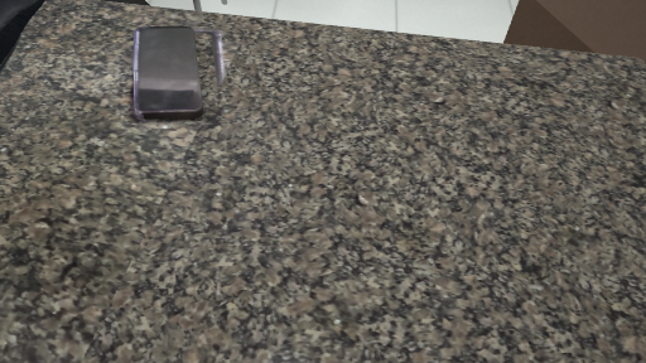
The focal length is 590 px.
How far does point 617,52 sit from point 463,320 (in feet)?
2.412

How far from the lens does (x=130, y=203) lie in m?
0.605

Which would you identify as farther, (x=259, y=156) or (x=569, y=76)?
(x=569, y=76)

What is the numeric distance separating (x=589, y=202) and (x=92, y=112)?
57.1 centimetres

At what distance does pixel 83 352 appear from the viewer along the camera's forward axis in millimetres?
500

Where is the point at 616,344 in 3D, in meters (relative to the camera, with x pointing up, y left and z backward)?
(-0.150, -0.269, -0.543)

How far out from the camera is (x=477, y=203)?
2.101 feet

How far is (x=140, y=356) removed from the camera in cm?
50.1

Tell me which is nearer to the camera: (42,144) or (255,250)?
(255,250)

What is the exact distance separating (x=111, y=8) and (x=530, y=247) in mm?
629

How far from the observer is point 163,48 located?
0.751m

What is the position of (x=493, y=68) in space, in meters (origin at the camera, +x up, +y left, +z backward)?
(0.152, -0.230, -0.798)

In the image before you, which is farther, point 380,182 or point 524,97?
point 524,97

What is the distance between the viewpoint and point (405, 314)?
1.792 feet

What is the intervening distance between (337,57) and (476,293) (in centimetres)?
37.3

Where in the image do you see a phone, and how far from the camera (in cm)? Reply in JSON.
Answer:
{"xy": [172, 61], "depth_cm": 73.6}

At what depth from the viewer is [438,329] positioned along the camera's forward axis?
53.9 centimetres

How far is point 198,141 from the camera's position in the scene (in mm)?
668
